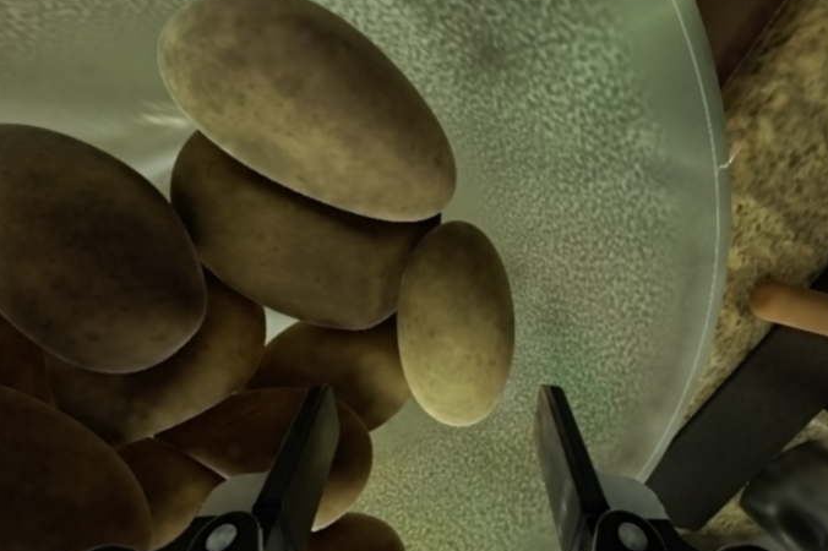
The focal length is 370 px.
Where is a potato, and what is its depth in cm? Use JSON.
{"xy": [452, 274], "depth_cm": 12.2}
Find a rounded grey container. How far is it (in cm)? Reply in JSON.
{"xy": [802, 491], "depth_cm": 35.7}
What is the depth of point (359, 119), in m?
0.090
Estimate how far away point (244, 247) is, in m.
0.121
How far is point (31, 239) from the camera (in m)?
0.083
